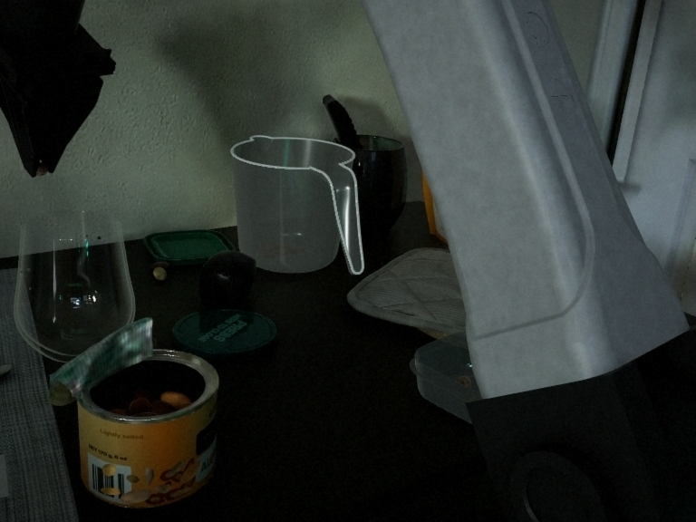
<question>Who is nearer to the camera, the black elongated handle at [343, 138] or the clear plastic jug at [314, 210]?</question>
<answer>the clear plastic jug</answer>
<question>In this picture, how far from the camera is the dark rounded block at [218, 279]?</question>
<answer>71.6 cm</answer>
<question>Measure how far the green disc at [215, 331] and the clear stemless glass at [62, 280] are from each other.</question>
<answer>14.6 cm</answer>
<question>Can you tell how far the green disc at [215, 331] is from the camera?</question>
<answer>67.9 cm</answer>
